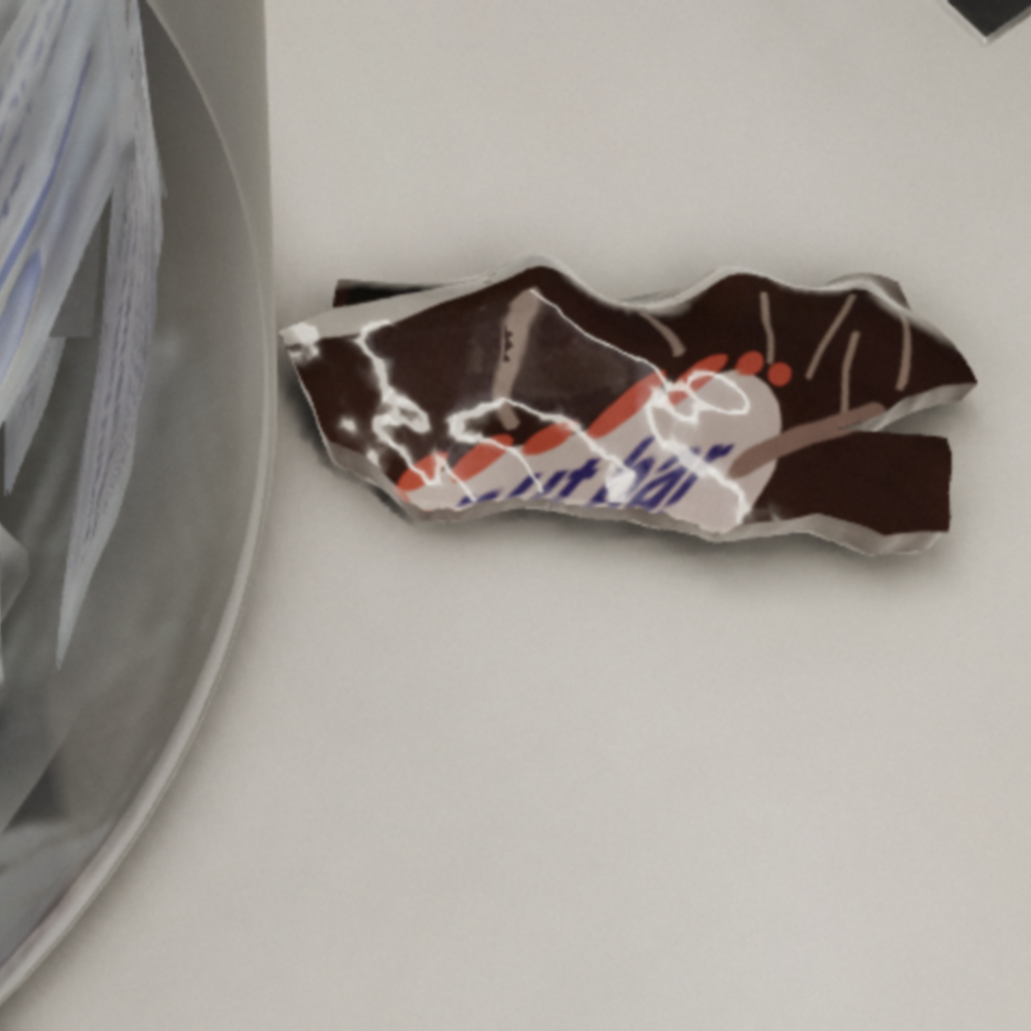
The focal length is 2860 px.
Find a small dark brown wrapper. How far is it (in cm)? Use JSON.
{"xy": [767, 404], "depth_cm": 35.1}
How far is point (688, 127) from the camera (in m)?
0.388
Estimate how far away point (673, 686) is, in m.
0.351
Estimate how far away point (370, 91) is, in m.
0.386
